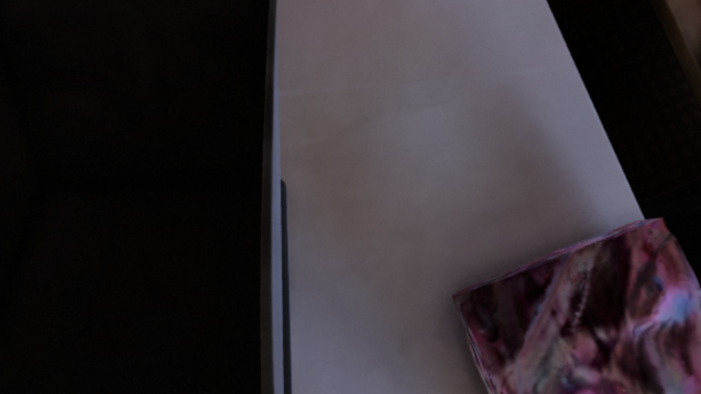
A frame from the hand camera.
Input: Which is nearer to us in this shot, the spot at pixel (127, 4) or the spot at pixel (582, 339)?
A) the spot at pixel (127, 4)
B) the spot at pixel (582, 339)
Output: A) the spot at pixel (127, 4)
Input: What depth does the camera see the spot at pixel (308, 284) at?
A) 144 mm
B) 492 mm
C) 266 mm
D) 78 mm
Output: B) 492 mm
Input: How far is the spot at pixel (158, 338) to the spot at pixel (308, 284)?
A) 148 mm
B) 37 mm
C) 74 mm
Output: A) 148 mm
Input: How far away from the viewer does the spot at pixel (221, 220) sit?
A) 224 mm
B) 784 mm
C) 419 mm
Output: C) 419 mm
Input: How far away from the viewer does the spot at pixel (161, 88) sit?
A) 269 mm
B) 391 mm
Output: B) 391 mm
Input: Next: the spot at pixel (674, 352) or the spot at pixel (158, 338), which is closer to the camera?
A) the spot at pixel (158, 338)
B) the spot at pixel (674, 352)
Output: A) the spot at pixel (158, 338)
